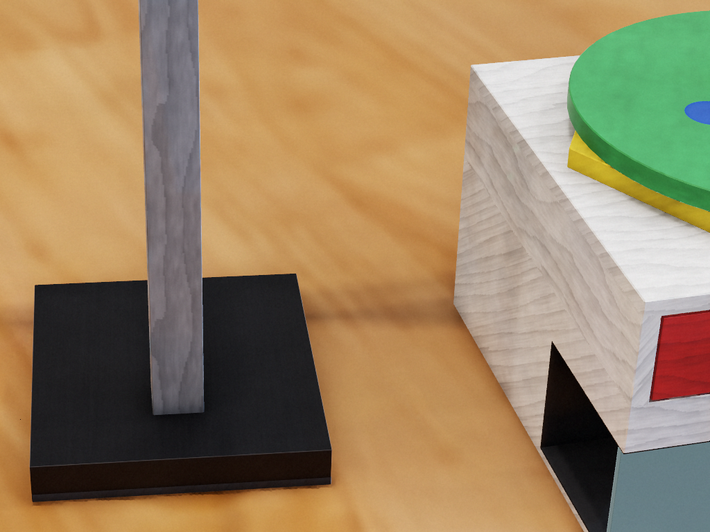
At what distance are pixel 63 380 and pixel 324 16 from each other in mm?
292

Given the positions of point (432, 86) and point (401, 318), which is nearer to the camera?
point (401, 318)

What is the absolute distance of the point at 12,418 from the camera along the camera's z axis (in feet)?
1.688

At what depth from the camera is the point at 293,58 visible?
72.3 centimetres

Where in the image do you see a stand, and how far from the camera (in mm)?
(236,386), 510 mm

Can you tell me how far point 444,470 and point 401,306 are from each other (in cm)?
8.3

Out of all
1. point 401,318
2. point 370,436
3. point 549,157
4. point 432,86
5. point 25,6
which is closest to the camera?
point 549,157

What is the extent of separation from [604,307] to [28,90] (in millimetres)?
316

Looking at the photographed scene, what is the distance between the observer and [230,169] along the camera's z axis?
0.643m

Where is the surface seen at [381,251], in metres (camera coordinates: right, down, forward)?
(0.009, -0.005, 0.599)

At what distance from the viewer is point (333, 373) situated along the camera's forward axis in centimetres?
53.8

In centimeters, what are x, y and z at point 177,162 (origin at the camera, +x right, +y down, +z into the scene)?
(-4.5, -2.6, 45.7)

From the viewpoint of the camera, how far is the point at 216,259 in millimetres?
591

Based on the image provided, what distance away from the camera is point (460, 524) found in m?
0.481

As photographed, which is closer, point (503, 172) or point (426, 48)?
point (503, 172)

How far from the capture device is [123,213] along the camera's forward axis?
0.615m

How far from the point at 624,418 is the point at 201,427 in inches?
4.68

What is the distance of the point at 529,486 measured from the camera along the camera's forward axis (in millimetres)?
496
